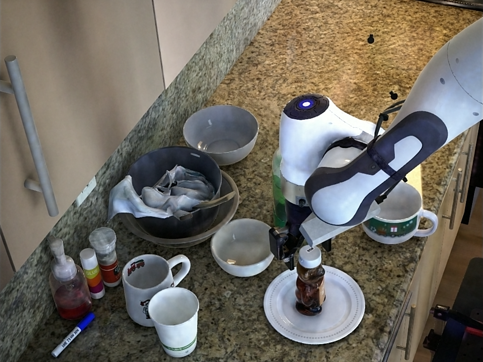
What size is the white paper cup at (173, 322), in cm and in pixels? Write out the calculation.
Actual size ≈ 12.8 cm
Edges: (173, 287), (173, 356)
Size in pixels = 356 − 287 = 69 px
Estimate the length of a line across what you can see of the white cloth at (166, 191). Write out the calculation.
Actual size ≈ 21.1 cm
Edges: (108, 205), (209, 182)
Size in pixels = √((209 − 108)² + (205 − 182)²) = 104 px
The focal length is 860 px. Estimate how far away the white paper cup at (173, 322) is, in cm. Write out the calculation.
Depth = focal length × actual size ÷ size in pixels = 860 × 12.8 ÷ 69 = 159.5 cm
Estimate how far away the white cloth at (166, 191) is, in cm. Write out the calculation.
Depth = focal length × actual size ÷ size in pixels = 860 × 21.1 ÷ 104 = 174.5 cm
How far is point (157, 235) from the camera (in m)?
1.702
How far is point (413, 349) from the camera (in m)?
2.354
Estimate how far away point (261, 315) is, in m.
1.617
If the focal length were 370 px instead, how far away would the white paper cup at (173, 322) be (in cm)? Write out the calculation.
Depth = focal length × actual size ÷ size in pixels = 370 × 12.8 ÷ 69 = 68.6 cm
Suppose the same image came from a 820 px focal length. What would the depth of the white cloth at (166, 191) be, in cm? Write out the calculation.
Depth = focal length × actual size ÷ size in pixels = 820 × 21.1 ÷ 104 = 166.4 cm
